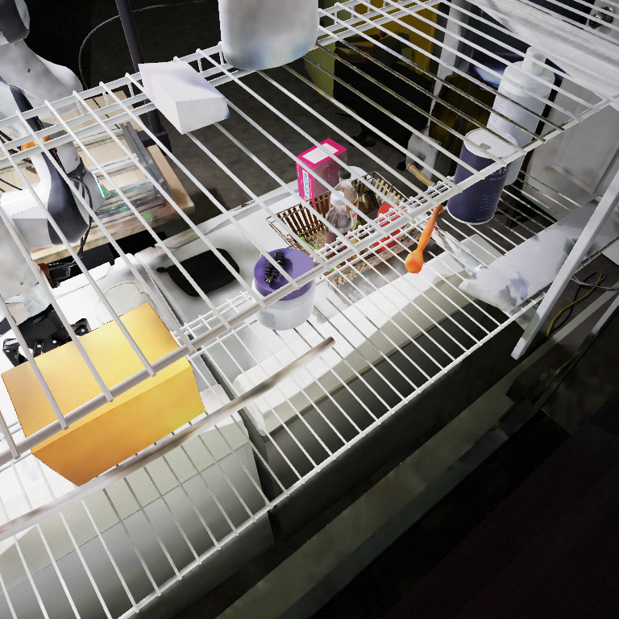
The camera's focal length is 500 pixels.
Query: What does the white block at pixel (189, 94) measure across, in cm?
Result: Around 4.6 centimetres
